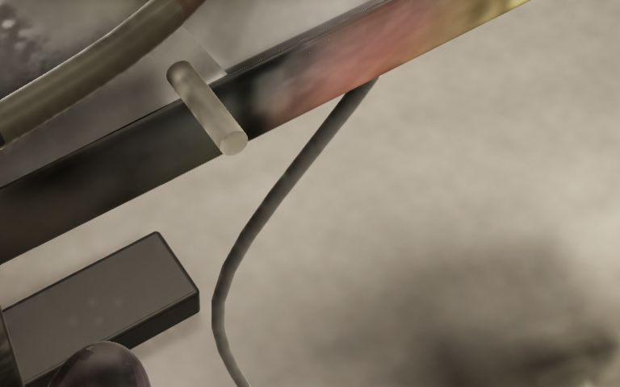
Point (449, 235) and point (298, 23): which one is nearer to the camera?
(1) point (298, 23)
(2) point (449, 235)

(1)

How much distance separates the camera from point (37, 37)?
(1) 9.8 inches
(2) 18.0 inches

(1)

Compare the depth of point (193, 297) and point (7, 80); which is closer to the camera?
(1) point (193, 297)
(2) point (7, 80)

(2)

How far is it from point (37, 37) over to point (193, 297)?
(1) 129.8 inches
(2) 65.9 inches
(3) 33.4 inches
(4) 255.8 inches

(3)

